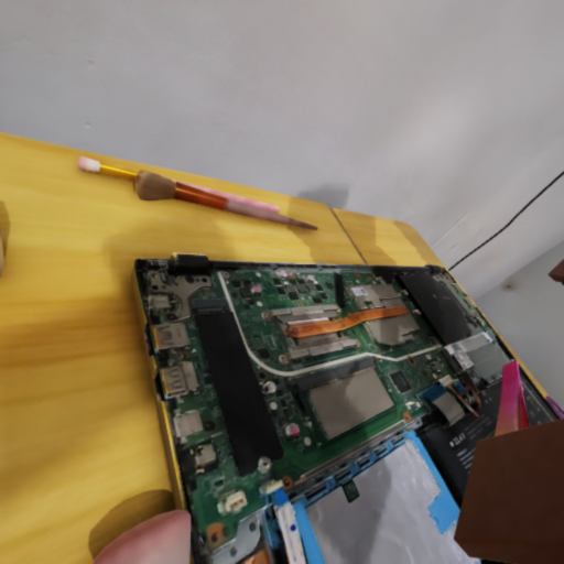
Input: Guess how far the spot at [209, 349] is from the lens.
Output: Roughly 5.9 inches
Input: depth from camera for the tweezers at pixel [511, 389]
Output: Roughly 4.3 inches
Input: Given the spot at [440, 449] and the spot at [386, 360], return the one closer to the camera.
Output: The spot at [440, 449]
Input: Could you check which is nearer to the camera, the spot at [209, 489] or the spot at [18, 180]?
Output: The spot at [209, 489]
